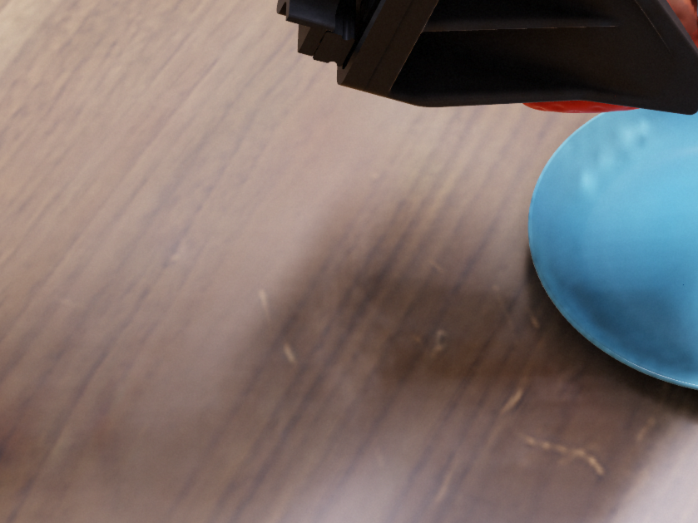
- range to pixel (x=595, y=356) (inches): 35.5
- range pixel (x=84, y=315) to pixel (x=457, y=461) (inches): 3.8
- pixel (x=373, y=238) depth (from camera) (inches): 36.4
- pixel (x=131, y=443) z-depth (inches): 34.7
